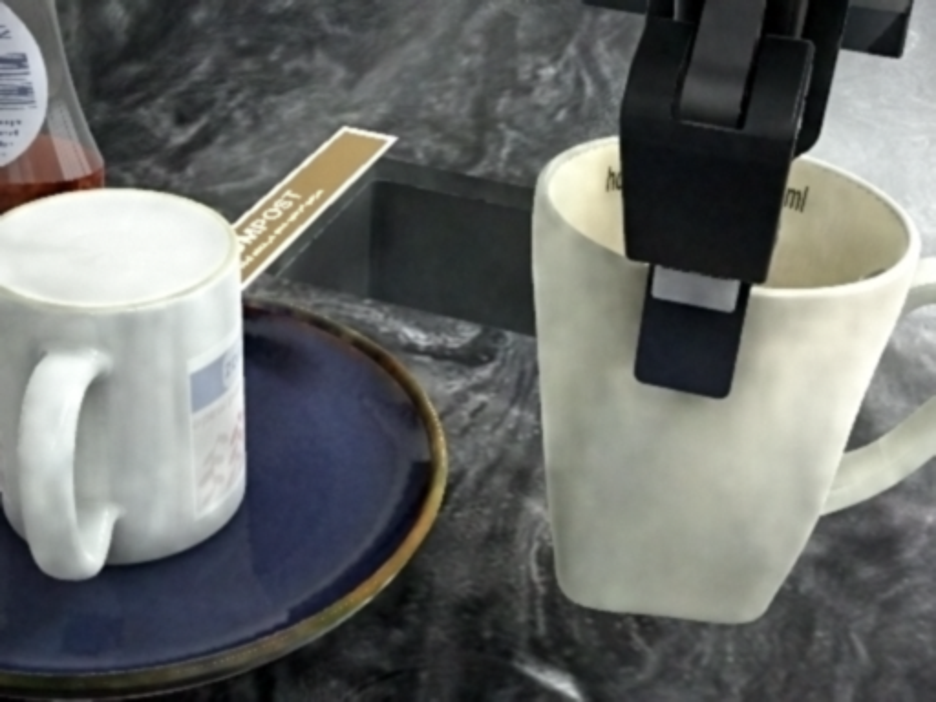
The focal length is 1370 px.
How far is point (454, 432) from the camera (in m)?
0.528
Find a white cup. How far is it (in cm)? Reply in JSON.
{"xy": [170, 417], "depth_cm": 41.6}
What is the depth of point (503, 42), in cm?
90.4
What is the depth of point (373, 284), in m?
0.778
